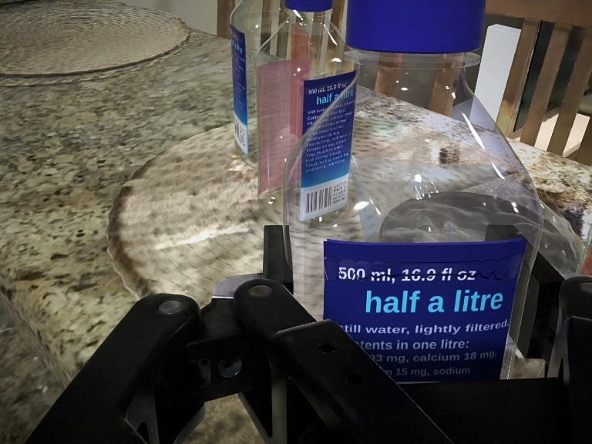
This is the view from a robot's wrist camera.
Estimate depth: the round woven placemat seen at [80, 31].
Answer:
About 88 cm from the camera.
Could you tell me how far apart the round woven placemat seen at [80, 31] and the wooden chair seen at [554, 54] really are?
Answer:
Roughly 72 cm.
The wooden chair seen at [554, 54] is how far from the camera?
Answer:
Maybe 86 cm.
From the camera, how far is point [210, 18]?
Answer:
About 136 cm.
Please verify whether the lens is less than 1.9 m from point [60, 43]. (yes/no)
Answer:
yes
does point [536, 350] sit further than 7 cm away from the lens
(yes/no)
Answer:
yes
